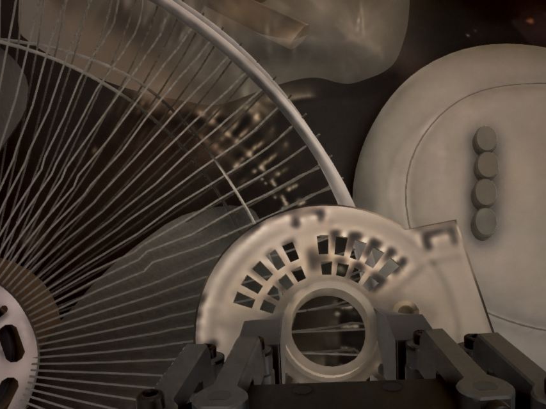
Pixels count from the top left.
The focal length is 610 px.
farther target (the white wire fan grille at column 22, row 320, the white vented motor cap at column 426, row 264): white wire fan grille
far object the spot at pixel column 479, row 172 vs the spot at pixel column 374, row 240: spot at pixel column 479, row 172
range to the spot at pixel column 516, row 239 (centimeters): 33.3
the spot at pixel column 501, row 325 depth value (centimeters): 33.6
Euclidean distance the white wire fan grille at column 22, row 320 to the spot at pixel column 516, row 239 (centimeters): 26.2
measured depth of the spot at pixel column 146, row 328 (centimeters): 32.3
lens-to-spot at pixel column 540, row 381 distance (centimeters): 11.9
